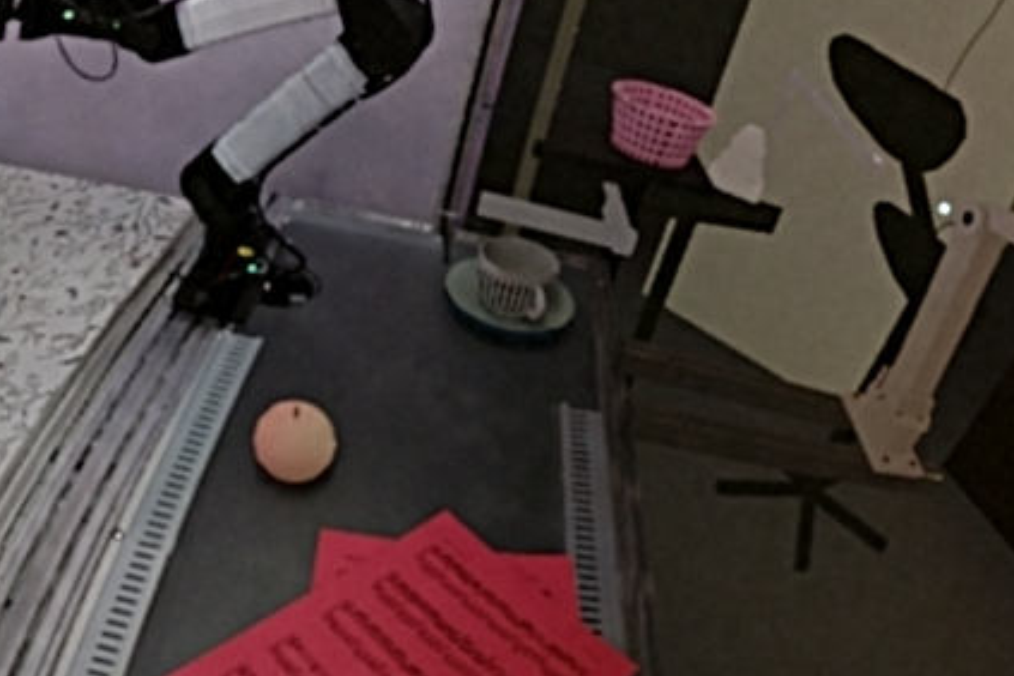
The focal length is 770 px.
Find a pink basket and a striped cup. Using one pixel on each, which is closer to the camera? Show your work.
Pink basket: at (655, 133), depth ≈ 118.0 cm
Striped cup: at (535, 269), depth ≈ 93.1 cm
Comparison: 93.1 < 118.0
Answer: striped cup
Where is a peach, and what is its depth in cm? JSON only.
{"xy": [288, 449], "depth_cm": 58.6}
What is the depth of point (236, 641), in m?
0.48
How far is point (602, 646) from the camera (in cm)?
56.3
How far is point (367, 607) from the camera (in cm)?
53.9
